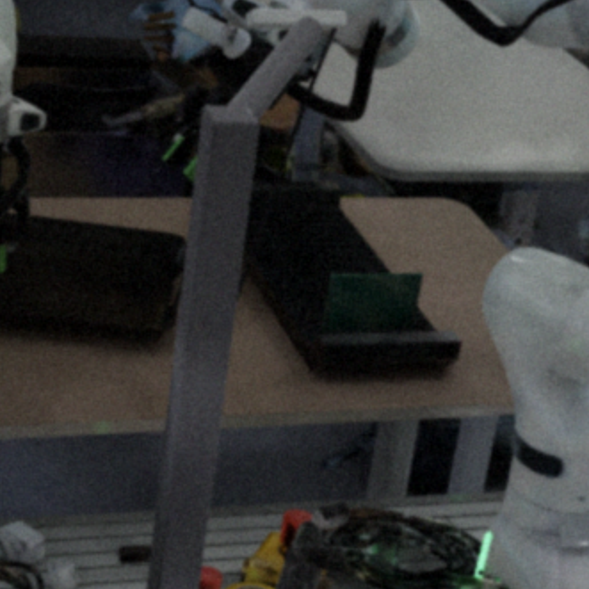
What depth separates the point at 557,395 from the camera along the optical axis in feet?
6.709

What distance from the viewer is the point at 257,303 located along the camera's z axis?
250.3 cm

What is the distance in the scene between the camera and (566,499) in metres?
2.053

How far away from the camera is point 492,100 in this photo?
3.335m

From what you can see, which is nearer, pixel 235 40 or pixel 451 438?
pixel 235 40

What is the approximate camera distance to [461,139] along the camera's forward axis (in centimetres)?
314.5

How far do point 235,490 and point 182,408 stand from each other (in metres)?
2.341

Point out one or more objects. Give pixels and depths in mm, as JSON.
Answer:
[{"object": "green circuit board", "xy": [395, 294], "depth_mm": 2405}]

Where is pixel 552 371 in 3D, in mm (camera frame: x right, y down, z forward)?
(268, 79, 2031)

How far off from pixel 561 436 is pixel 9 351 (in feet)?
2.198

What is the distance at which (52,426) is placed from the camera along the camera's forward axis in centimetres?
217.0

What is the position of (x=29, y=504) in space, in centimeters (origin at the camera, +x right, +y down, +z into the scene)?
(-48.8, 38.8, 365.7)

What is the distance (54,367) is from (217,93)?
38.0 centimetres

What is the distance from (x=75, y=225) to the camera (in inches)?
101.39

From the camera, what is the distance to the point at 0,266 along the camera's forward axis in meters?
2.386

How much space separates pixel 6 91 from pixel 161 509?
0.830 metres

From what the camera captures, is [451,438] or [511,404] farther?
[451,438]

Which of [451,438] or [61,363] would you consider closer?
[61,363]
